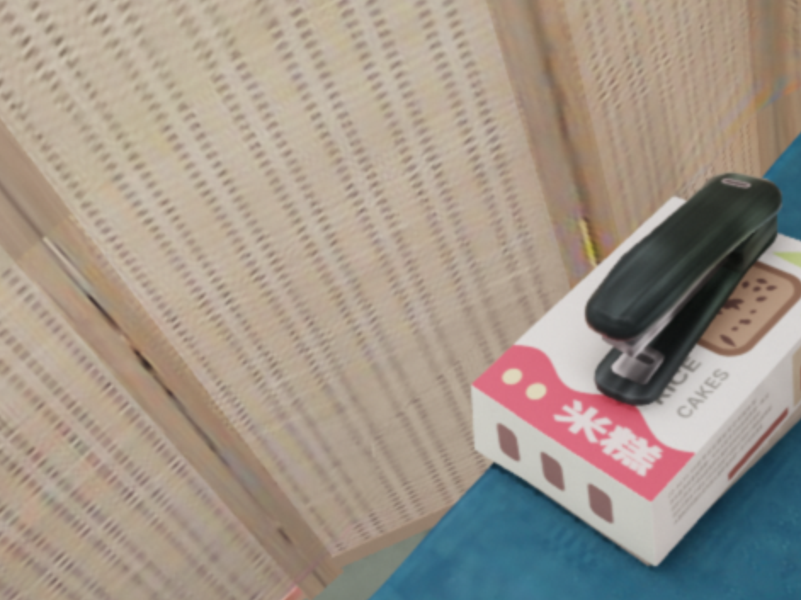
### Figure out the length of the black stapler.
It comes to about 0.129 m.

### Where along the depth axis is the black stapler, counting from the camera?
0.424 m or so.

